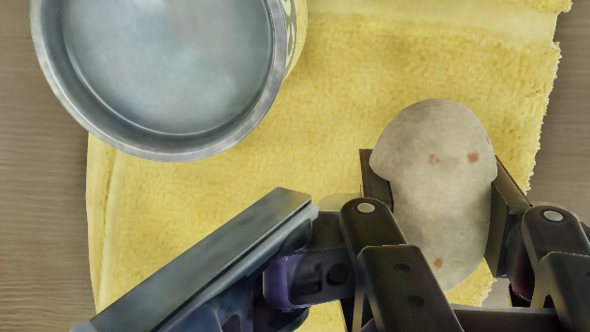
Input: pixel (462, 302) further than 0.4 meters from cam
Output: No
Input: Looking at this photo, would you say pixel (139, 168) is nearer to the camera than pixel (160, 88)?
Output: No
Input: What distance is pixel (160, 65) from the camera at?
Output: Roughly 0.141 meters
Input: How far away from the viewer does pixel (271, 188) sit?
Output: Roughly 0.207 meters
